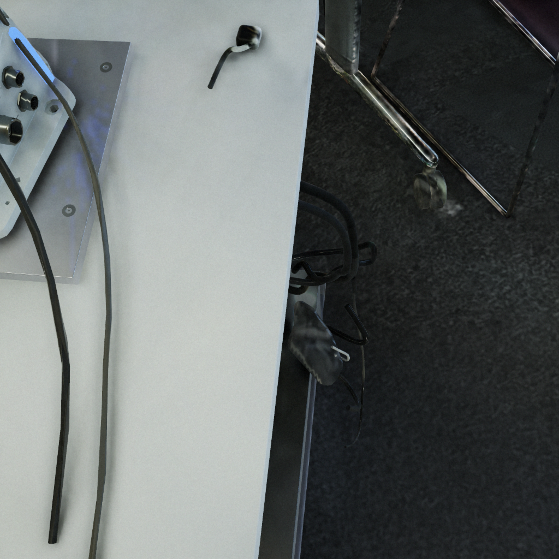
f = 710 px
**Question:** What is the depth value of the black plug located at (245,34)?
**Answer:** approx. 0.68 m

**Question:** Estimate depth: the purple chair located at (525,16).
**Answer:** approx. 1.11 m

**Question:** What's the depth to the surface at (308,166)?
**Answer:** approx. 1.51 m

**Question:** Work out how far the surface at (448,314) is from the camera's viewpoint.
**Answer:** approx. 1.36 m

